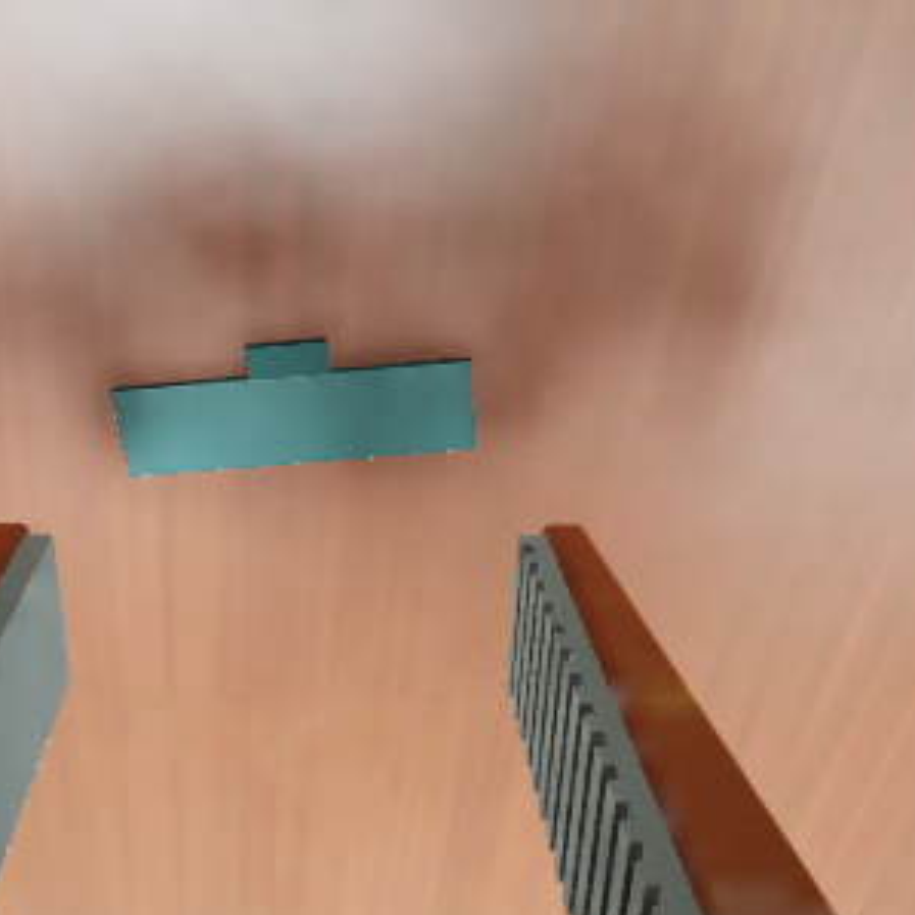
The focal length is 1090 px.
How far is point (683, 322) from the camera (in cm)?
15.8
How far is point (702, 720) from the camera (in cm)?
8.9
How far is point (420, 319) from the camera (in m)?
0.158
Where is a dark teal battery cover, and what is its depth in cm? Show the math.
Location: (163, 439)
Endpoints: (116, 416), (470, 387)
Span in pixels = √((470 - 116)² + (416 - 387)²) = 355 px
True span ≈ 5.3 cm
Depth = focal length × true span / span in pixels = 1090 × 5.3 / 355 = 16.3 cm
